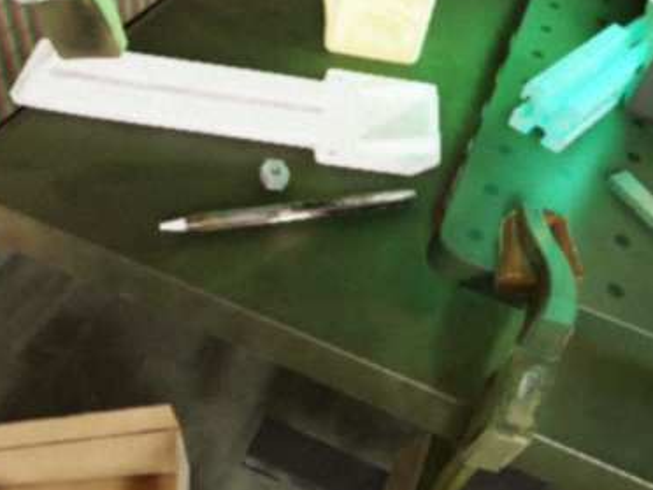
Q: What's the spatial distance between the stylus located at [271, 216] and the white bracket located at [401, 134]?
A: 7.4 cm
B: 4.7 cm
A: A
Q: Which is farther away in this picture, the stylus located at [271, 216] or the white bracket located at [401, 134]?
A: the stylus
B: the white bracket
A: B
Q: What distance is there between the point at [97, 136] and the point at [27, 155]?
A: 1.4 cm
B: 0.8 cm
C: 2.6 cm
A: C
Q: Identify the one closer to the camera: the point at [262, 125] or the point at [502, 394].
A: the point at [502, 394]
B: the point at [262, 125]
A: A
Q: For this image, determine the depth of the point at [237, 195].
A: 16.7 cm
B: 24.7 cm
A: B
